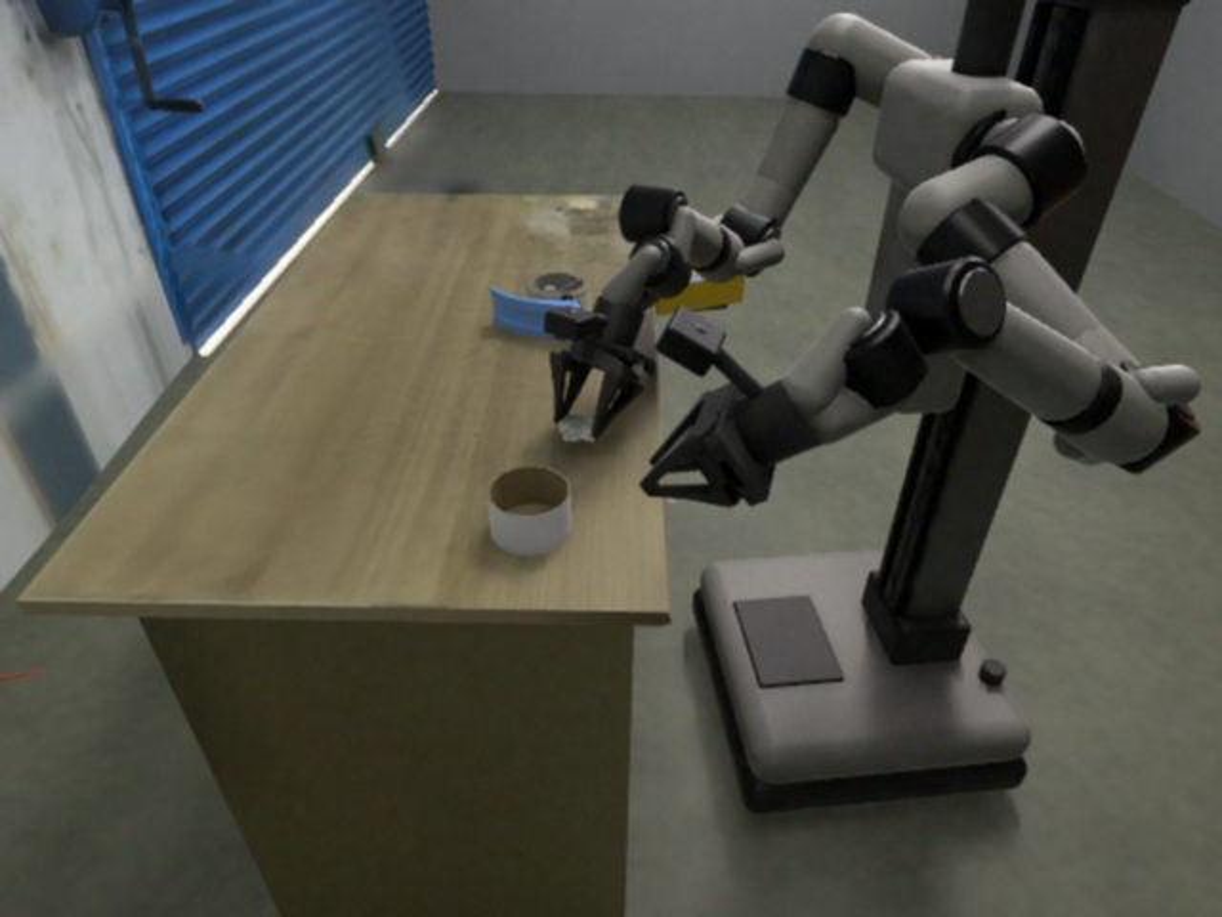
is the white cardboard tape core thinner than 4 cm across No
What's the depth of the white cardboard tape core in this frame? 83.1 cm
